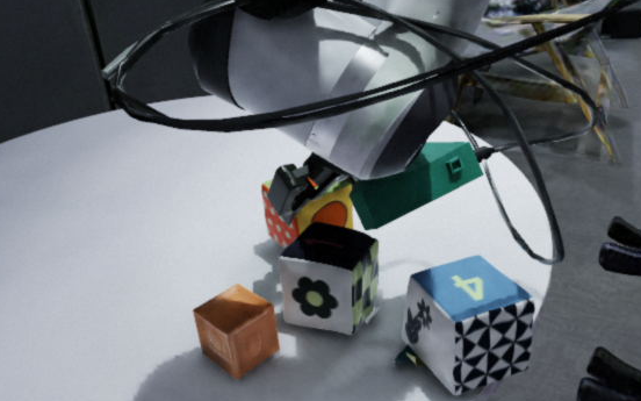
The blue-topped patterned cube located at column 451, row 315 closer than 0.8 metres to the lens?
Yes.

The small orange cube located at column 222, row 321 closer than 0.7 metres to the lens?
Yes.

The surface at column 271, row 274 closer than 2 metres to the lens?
Yes.

